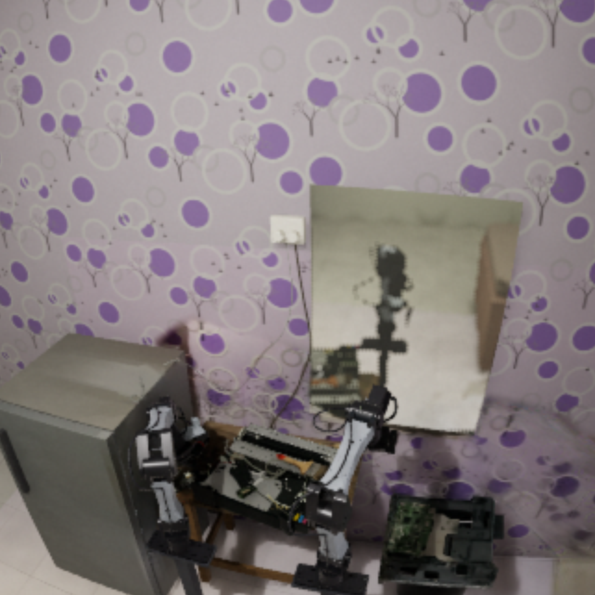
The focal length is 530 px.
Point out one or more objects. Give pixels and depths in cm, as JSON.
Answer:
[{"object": "dark grey printer housing", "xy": [471, 555], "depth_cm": 167.2}, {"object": "wall mirror", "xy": [375, 286], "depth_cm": 156.1}]

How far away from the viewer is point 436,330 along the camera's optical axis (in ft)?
5.20

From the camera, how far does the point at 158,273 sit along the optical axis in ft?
5.69

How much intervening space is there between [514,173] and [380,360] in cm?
71.6

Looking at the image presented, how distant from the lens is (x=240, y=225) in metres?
1.58

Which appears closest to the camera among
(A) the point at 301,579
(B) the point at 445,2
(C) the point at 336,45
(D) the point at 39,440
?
(B) the point at 445,2

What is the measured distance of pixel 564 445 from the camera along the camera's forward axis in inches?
66.61

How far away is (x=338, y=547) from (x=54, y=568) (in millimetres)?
1501

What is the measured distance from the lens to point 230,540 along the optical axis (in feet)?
7.24

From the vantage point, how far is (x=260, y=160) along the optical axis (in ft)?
4.79

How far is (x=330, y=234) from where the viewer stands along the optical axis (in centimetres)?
151.2

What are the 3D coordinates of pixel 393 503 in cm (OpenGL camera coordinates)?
(37.6, -78.2, -190.8)

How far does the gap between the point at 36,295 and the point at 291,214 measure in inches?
44.62

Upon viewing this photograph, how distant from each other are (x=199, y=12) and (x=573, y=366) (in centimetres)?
154.0

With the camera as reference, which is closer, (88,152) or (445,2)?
(445,2)

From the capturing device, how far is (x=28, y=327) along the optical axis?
80.51 inches

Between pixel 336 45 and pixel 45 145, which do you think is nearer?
pixel 336 45

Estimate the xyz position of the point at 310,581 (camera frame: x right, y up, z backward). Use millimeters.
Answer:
(52, -803, -1365)
